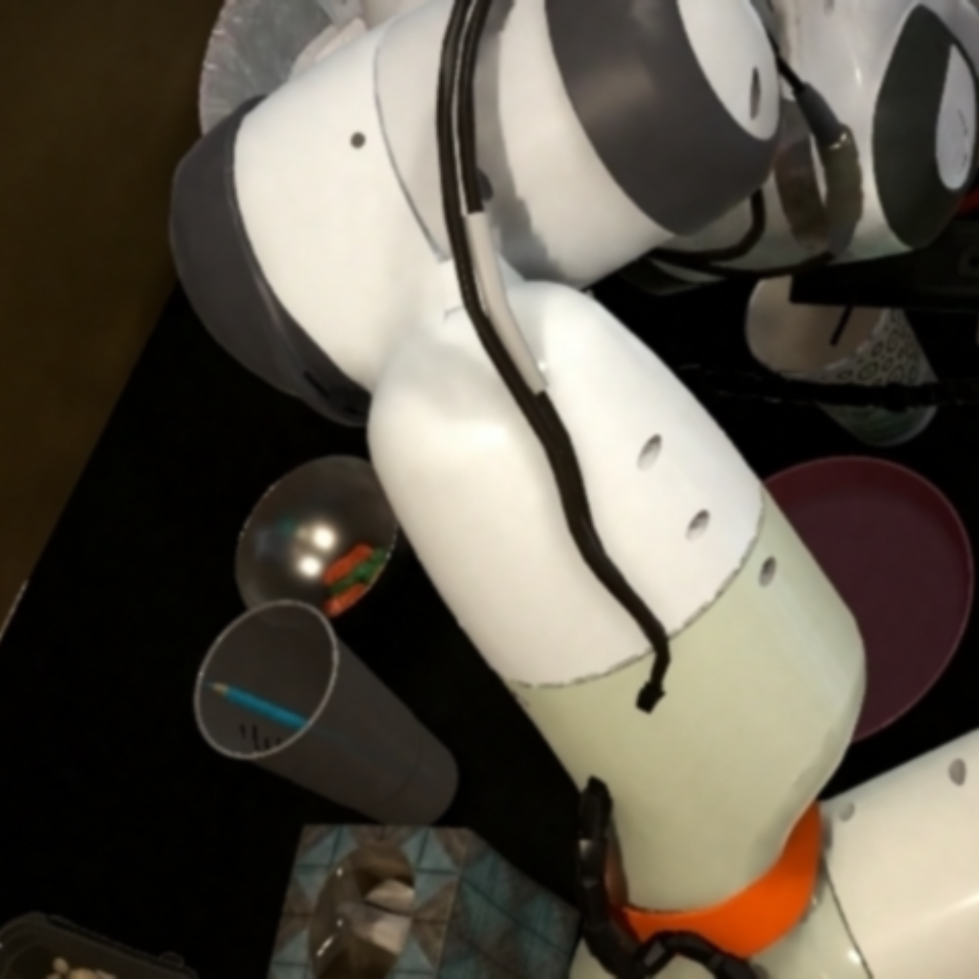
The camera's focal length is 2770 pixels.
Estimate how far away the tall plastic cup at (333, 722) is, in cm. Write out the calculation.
Real size ≈ 8.2 cm
Opposite edges: (275, 775), (379, 680)
Size in the image = √((379 - 275)² + (775 - 680)²) = 141 px
Distance from the camera = focal length × real size / size in the image = 2770 × 8.2 / 141 = 161.1 cm
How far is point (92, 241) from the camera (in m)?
1.970
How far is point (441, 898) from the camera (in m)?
1.496
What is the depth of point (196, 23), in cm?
200.8
